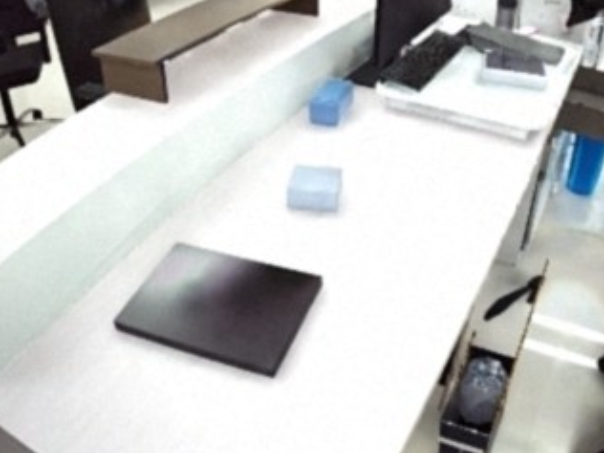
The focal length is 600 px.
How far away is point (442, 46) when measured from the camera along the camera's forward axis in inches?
65.27

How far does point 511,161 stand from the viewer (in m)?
1.297

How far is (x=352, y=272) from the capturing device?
1.021 m

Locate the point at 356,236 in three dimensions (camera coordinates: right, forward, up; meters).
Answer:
(0.099, 1.100, -0.017)

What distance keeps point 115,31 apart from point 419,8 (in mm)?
1157

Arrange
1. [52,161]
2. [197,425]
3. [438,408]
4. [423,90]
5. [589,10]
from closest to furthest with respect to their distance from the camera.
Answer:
[197,425] → [52,161] → [423,90] → [438,408] → [589,10]

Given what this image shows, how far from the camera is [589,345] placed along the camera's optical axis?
179.2 centimetres

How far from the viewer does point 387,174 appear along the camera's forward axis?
1.262 m

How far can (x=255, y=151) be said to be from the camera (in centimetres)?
135.6

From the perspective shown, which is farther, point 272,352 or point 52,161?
point 52,161

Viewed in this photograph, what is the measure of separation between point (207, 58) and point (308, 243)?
0.984 meters

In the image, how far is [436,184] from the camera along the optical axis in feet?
4.029

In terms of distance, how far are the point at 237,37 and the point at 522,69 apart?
0.977 m

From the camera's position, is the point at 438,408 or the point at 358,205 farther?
the point at 438,408

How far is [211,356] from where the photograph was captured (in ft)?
2.854

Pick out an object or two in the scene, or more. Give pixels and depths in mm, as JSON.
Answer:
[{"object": "white platform", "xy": [469, 92], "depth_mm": 1453}, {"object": "flat black slab", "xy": [218, 289], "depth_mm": 968}]

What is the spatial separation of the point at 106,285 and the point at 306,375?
40.3cm

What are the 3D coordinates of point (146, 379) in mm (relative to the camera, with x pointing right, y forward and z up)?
(-234, 853, -220)
